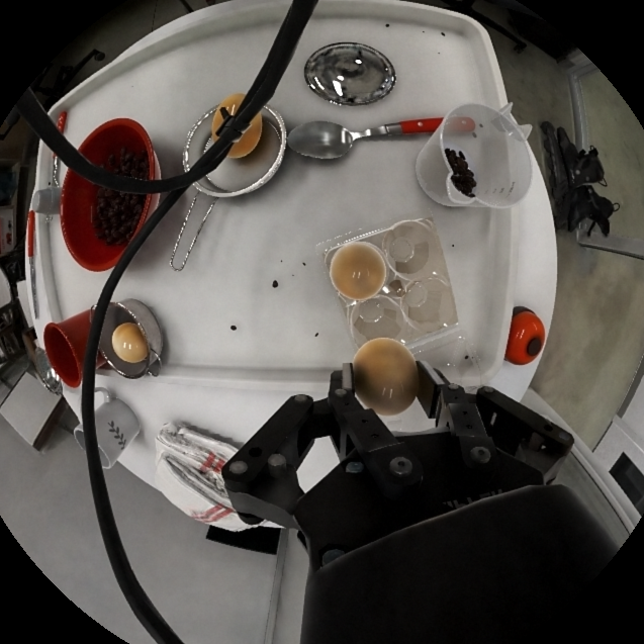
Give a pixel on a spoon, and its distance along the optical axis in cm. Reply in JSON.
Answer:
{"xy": [328, 142], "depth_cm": 19.8}

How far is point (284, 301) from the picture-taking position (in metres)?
0.256

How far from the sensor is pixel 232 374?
269 mm

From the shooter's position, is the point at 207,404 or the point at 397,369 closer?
the point at 397,369

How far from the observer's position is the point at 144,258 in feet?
0.802

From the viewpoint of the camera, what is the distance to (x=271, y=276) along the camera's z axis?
0.248m

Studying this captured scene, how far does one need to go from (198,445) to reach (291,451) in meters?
0.283

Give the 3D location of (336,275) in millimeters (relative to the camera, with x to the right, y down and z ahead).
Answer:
(10, -34, 190)

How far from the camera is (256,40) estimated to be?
0.157m

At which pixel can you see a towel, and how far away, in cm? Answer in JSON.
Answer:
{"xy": [177, 488], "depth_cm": 26.8}

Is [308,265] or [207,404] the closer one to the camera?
[308,265]

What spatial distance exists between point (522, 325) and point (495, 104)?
0.242 metres

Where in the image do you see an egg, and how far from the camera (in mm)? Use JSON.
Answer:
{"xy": [383, 385], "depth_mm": 138}

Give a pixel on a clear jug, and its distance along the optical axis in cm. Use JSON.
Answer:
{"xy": [479, 140], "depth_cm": 15.9}

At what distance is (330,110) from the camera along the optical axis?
7.52 inches

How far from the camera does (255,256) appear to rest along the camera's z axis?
242 mm

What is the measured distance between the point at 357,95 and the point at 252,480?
0.292 m

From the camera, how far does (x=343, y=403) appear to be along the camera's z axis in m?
0.109

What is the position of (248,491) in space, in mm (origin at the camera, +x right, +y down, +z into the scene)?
(-23, 52, 65)

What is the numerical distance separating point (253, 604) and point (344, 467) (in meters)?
0.703
